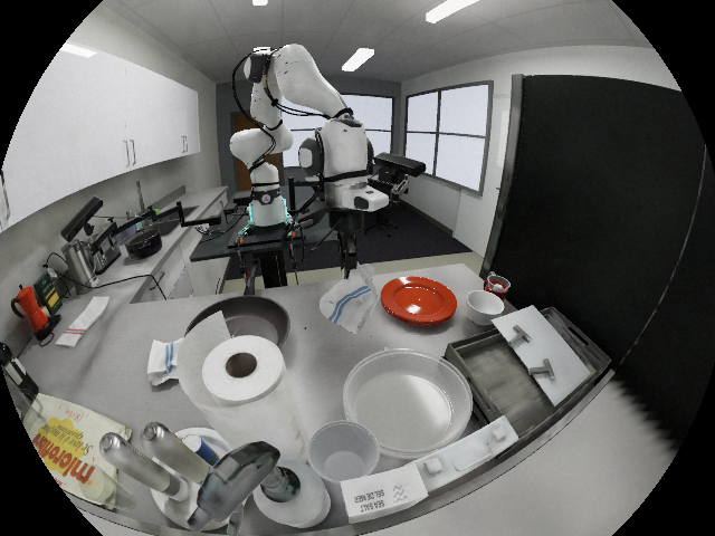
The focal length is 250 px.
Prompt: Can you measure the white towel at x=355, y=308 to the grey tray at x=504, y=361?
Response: Approx. 40.8 cm.

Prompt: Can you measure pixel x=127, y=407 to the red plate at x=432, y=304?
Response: Approx. 96.5 cm.

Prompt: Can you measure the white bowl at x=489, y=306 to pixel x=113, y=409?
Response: Approx. 118.0 cm.

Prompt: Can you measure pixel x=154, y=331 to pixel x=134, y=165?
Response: Approx. 130.7 cm.

